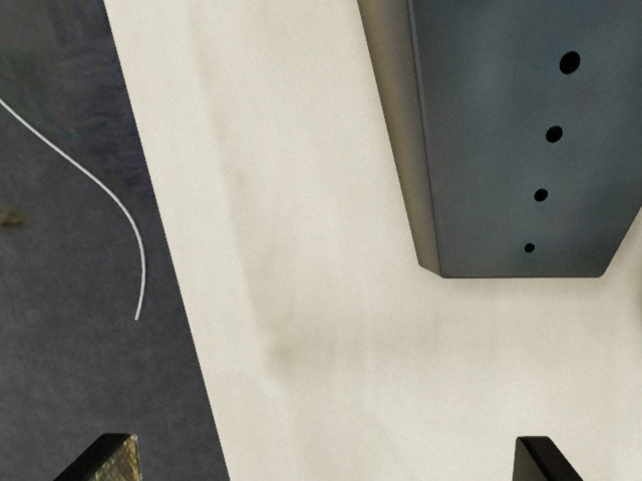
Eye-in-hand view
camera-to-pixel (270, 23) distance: 96 mm
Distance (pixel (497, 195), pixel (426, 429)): 93 mm
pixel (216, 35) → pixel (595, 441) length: 197 mm
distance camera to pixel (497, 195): 80 mm
